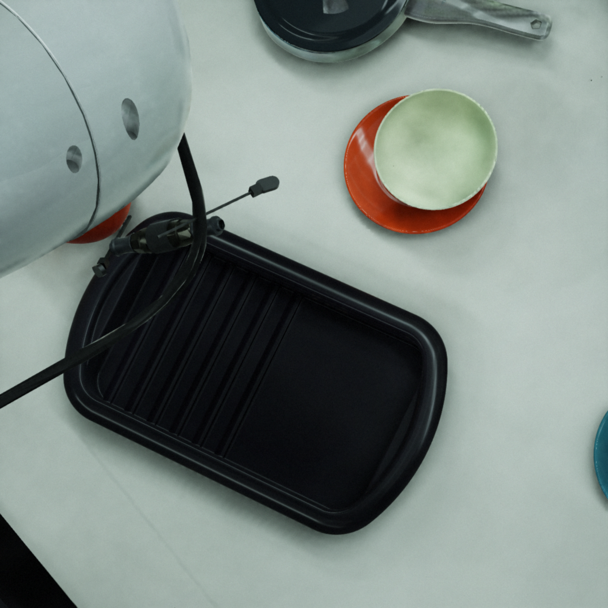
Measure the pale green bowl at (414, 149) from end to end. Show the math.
True size ≈ 8.1 cm
Endpoints: (373, 149), (497, 149)
Size in pixels = 497 − 373 = 124 px
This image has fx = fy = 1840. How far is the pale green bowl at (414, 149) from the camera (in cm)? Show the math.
Depth = focal length × true size ÷ size in pixels = 1840 × 8.1 ÷ 124 = 120.2 cm
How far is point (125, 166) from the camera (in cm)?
69.7
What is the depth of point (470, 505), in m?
1.20
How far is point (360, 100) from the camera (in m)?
1.27
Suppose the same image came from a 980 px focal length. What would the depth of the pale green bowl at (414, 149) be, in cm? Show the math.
Depth = focal length × true size ÷ size in pixels = 980 × 8.1 ÷ 124 = 64.0 cm
